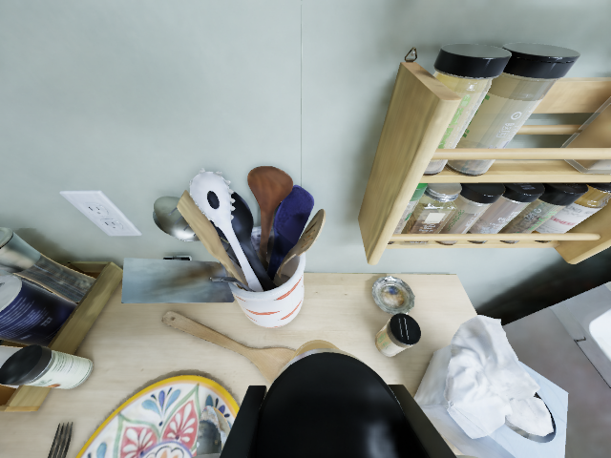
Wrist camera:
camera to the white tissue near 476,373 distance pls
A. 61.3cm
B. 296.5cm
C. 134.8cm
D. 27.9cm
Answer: D. 27.9cm
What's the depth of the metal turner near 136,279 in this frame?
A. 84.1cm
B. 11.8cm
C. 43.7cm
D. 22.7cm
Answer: D. 22.7cm
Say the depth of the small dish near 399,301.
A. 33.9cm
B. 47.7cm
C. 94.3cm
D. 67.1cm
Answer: B. 47.7cm
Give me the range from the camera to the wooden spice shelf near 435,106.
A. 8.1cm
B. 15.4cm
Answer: B. 15.4cm
